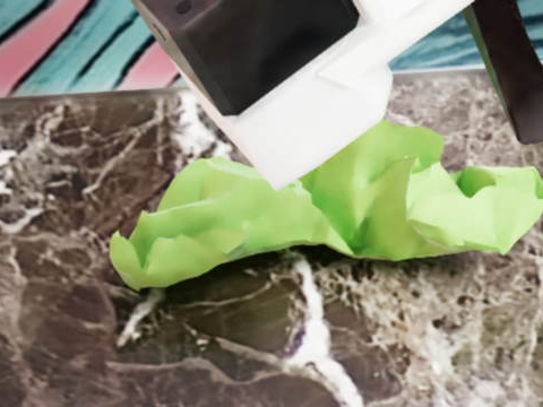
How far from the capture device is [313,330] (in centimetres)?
62.9

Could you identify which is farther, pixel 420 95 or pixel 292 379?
pixel 420 95

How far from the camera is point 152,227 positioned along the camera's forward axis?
642 mm

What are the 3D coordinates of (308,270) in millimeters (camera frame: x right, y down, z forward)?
(9, 17, 650)

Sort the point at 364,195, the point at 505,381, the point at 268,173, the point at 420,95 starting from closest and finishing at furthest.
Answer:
the point at 268,173 < the point at 505,381 < the point at 364,195 < the point at 420,95

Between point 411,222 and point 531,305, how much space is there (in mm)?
39

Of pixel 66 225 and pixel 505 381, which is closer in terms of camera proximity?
pixel 505 381

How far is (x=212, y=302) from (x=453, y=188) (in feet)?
0.220

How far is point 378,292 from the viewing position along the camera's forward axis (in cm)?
64.2

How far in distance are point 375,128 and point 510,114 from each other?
0.090 metres

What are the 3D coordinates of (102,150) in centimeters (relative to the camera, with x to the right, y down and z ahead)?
(-4.6, -1.4, 69.6)

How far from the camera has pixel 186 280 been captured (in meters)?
0.647

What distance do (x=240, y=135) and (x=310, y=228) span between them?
0.193 m

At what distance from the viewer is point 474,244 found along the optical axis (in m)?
0.634

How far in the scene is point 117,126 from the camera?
0.706 m

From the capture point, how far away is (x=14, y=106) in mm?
715

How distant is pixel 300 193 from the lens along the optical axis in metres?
0.642
